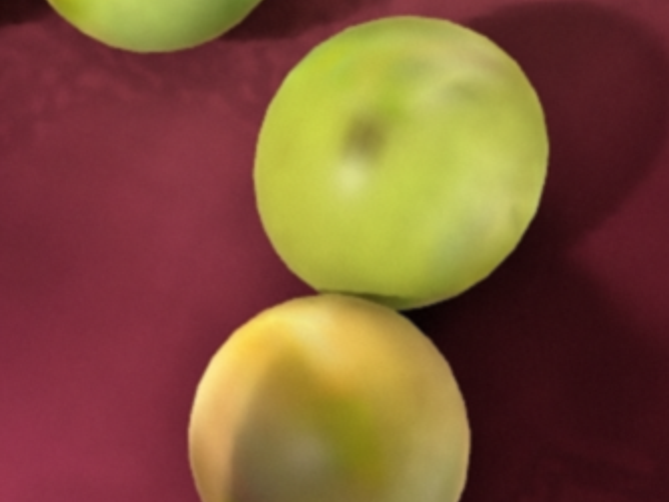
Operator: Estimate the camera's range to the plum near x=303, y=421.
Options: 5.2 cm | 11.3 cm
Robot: 11.3 cm
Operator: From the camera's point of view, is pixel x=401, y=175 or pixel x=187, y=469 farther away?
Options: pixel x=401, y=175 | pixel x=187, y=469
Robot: pixel x=187, y=469
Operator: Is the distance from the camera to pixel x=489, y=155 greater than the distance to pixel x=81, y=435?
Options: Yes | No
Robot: No
